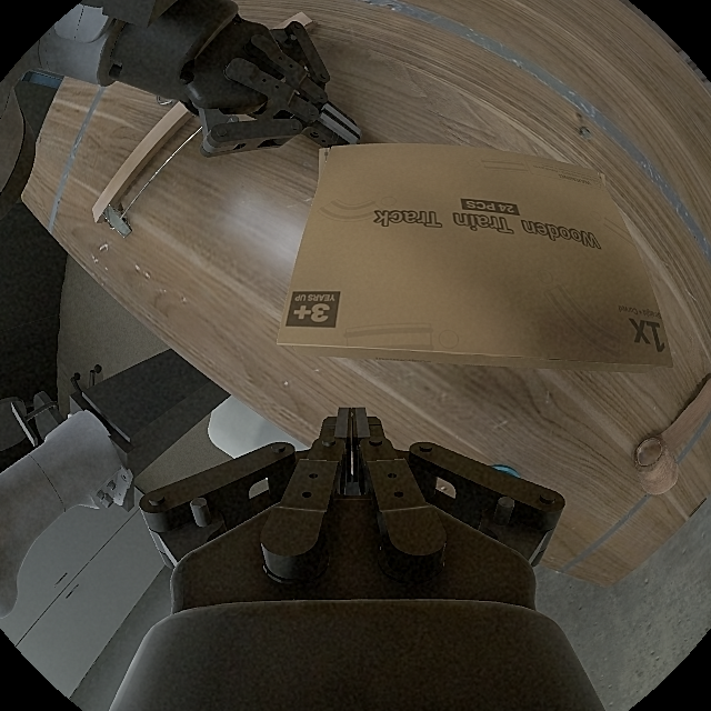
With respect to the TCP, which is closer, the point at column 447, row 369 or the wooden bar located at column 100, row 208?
the point at column 447, row 369
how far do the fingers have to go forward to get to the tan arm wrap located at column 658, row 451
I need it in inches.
2.6 inches
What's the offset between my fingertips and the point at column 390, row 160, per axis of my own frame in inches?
0.9 inches to the right / 5.9 inches up / 1.5 inches forward
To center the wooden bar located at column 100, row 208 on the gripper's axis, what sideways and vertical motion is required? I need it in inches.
12.8 inches to the left / 7.8 inches up
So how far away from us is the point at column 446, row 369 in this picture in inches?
10.9 inches
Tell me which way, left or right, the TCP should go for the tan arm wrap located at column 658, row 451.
right
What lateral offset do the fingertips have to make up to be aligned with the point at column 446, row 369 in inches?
3.4 inches to the right
